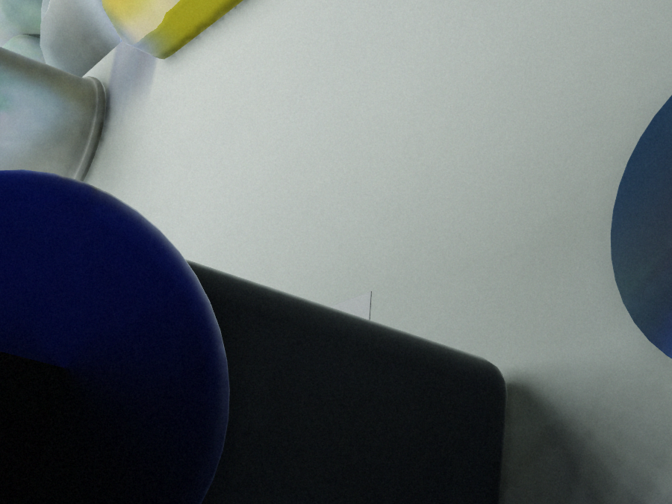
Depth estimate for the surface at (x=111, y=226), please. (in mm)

183

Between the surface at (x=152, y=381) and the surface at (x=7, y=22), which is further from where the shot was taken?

surface at (x=7, y=22)

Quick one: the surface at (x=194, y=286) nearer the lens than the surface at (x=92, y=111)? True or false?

True.

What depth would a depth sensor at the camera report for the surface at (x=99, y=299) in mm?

178

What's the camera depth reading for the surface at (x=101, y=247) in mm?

181

